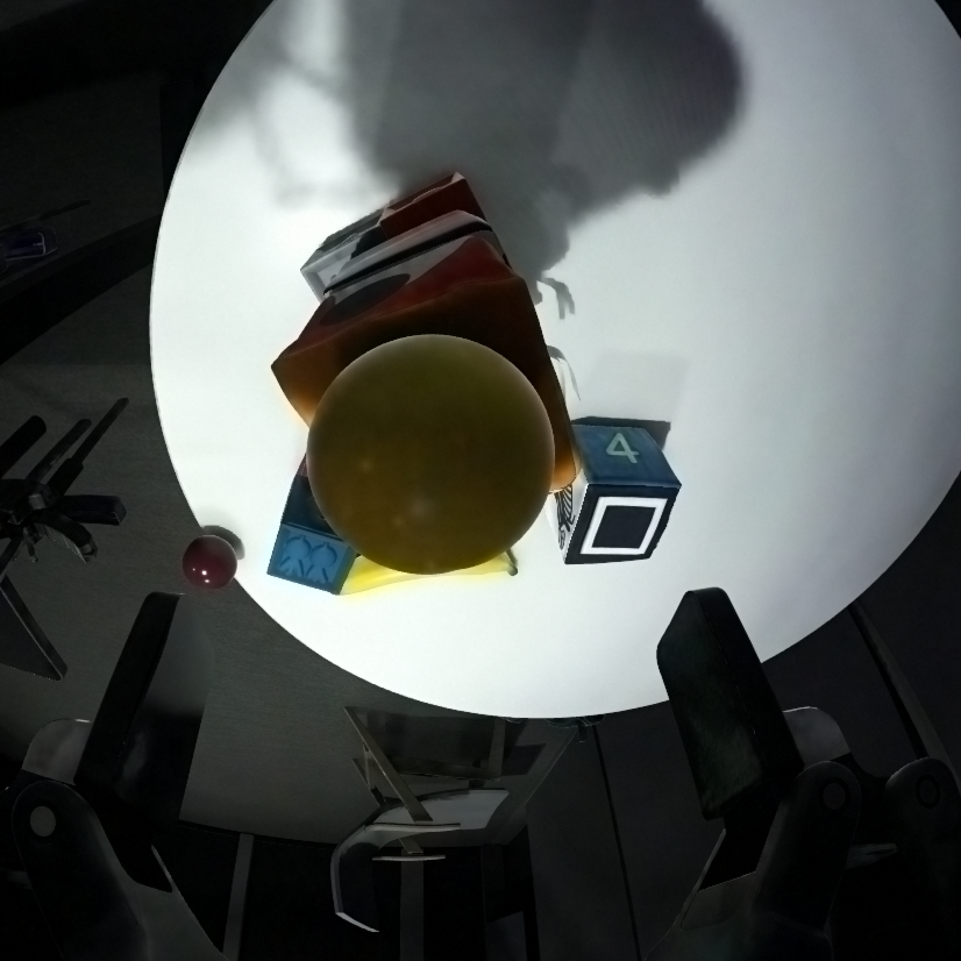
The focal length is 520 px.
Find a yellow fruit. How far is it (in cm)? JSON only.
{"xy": [426, 463], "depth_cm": 10.1}
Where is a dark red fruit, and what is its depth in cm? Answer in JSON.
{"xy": [211, 571], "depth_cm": 43.4}
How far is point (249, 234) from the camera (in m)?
0.325
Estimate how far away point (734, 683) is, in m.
0.060
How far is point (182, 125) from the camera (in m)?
0.794
